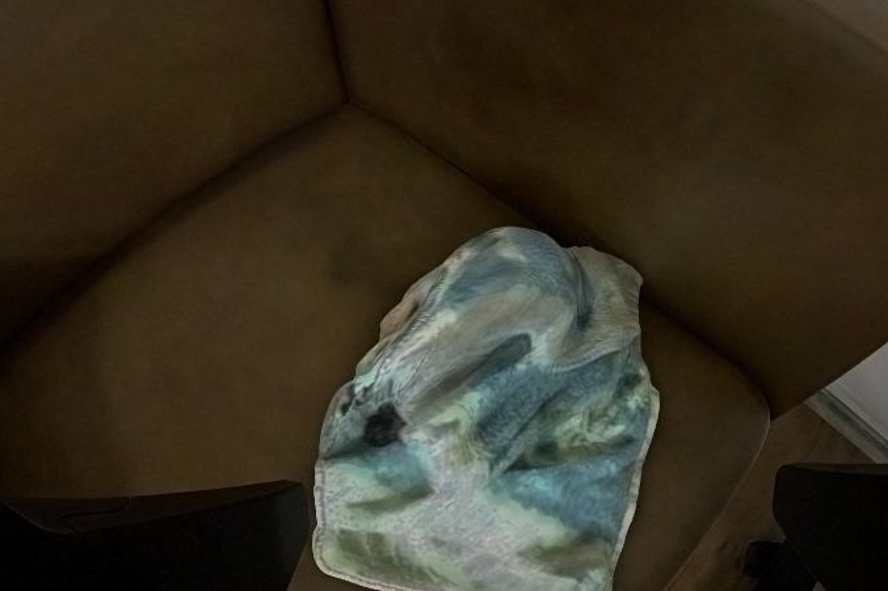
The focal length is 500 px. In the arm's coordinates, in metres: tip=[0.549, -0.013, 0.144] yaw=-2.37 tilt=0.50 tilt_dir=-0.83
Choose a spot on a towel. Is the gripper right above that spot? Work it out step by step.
Towel: at (468, 505)
Spot straight below the gripper: (503, 545)
Error right in the picture ≈ -0.017 m
Error up in the picture ≈ 0.021 m
Picture right, in the arm's axes = (cos(yaw), sin(yaw)) = (cos(-2.37), sin(-2.37)) = (-0.717, -0.697)
Picture up, in the arm's axes = (-sin(yaw), cos(yaw)) = (0.697, -0.717)
Move = error right × picture right + error up × picture up = -0.017 × (-0.717, -0.697) + 0.021 × (0.697, -0.717) = (0.027, -0.003) m
Goal = tip + move = (0.549, -0.013) + (0.027, -0.003) = (0.576, -0.016) m
Length of the move = √(0.027² + (-0.003)²) = 0.027 m
Lined up (within 0.02 m)? 0.027 ≥ 0.02, so no
